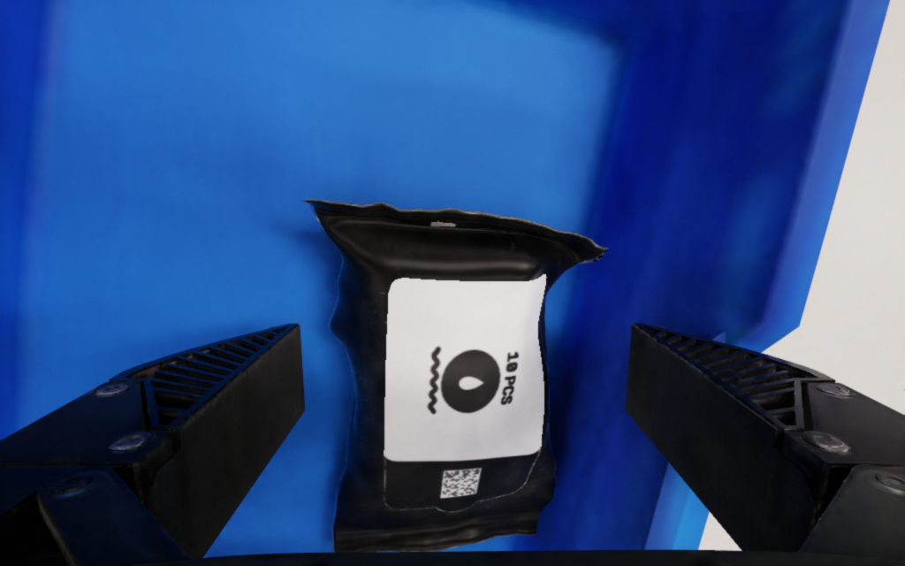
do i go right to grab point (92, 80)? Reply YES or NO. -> NO
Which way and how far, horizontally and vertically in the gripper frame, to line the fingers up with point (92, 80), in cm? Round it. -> Left: 12 centimeters, then up: 8 centimeters
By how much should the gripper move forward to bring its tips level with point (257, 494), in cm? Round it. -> 2 centimeters
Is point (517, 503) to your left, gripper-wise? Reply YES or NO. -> NO
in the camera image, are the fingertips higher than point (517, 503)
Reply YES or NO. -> YES
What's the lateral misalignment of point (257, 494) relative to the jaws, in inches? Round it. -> Left: 3 inches
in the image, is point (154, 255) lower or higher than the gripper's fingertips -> Higher
